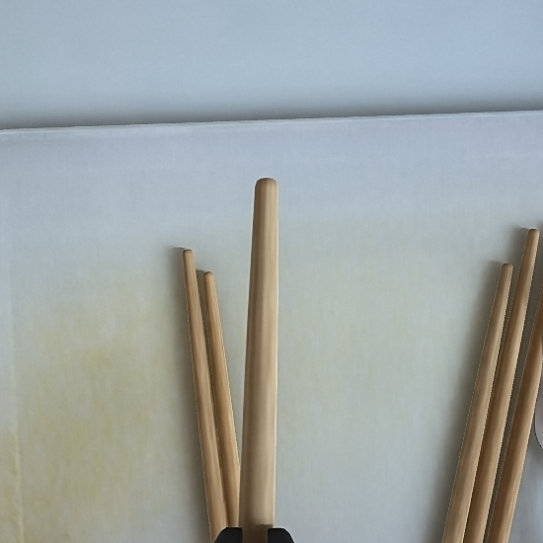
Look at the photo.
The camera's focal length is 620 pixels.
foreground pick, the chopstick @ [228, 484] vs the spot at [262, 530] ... spot at [262, 530]
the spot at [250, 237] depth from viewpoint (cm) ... 21.5
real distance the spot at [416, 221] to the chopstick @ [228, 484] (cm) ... 11.2
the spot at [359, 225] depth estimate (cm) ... 21.6
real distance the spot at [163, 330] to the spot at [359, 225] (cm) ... 7.8
